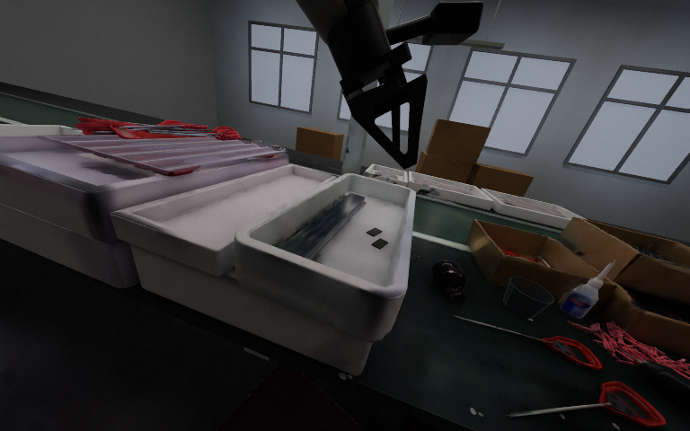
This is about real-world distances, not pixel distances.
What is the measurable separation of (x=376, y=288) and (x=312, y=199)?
8.05 inches

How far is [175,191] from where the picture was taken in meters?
0.309

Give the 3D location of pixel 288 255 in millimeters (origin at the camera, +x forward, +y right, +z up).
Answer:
(190, -50, -36)

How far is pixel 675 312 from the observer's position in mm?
455

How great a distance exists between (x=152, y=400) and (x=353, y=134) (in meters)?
1.125

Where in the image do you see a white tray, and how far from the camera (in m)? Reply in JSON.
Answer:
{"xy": [338, 287], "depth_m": 0.175}

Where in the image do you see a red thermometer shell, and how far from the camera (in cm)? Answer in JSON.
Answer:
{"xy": [583, 356], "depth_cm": 31.6}

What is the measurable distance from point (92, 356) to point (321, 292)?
1264mm

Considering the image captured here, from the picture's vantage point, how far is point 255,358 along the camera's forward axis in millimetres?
927

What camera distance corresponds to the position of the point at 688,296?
0.390 metres

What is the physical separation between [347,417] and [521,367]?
1.634 ft

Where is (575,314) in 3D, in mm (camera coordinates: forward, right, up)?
(388, 422, -182)

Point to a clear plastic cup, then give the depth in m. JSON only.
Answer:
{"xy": [522, 289], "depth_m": 0.402}

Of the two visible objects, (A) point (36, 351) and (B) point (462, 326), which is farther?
(A) point (36, 351)

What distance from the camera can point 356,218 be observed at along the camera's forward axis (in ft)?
1.317

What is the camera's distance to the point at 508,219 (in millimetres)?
887

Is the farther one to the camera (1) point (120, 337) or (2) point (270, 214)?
(1) point (120, 337)

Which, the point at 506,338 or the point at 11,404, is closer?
the point at 506,338

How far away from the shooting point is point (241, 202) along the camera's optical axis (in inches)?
14.91

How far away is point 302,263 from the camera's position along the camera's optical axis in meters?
0.183
